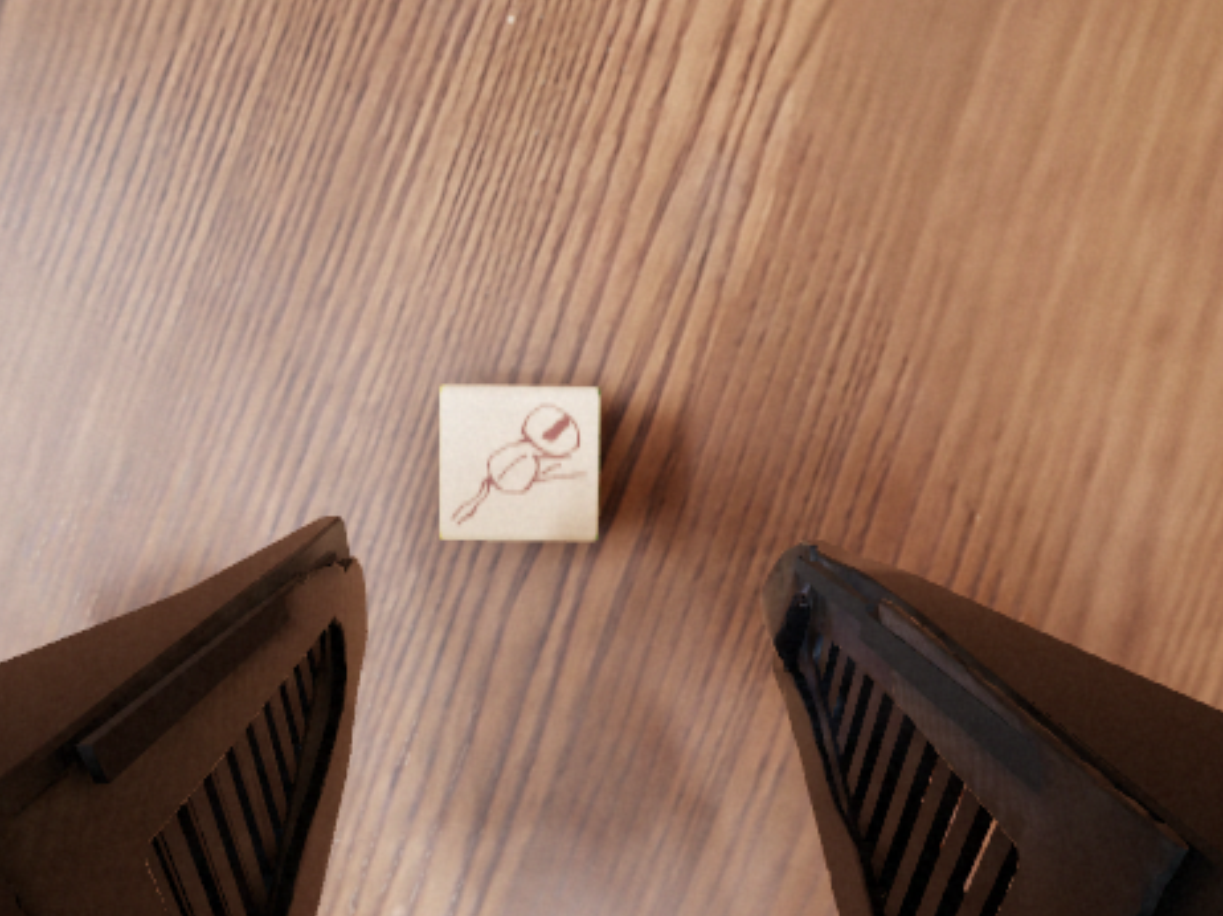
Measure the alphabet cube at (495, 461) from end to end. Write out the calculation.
True span ≈ 3.0 cm
Endpoints: (439, 461), (597, 461)
Apparent span = 597 - 439 = 158 px
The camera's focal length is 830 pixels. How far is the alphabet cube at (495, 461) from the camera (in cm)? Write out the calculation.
Distance = focal length * true span / apparent span = 830 * 3.0 / 158 = 15.8 cm
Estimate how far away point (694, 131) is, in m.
0.183
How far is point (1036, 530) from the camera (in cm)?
19.3
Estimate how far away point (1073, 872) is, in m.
0.053
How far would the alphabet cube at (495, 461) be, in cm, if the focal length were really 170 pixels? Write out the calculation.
Distance = focal length * true span / apparent span = 170 * 3.0 / 158 = 3.2 cm
